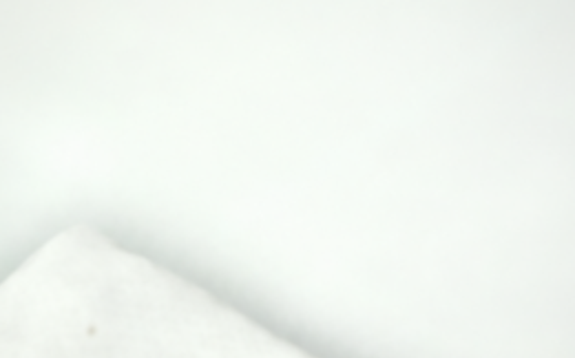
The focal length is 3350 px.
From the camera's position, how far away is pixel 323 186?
0.634 meters

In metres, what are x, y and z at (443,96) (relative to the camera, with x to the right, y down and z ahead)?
(0.030, -0.016, 0.635)

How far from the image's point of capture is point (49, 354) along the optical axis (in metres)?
0.607

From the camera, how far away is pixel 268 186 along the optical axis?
0.638m

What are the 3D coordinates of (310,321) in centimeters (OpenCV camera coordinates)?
(0.4, 2.7, 62.3)

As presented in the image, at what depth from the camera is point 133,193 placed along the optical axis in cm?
64.6

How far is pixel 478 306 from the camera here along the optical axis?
0.614 meters

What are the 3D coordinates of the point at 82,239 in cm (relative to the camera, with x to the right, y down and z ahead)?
(-3.8, 1.1, 62.7)

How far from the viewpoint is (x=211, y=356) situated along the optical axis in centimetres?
60.3

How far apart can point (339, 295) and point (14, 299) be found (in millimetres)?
60

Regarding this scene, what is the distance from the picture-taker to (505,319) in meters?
0.611

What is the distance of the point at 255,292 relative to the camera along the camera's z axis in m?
0.629

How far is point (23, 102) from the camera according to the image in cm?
66.2

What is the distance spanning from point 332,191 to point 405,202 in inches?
0.58

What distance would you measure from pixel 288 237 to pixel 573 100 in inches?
2.34
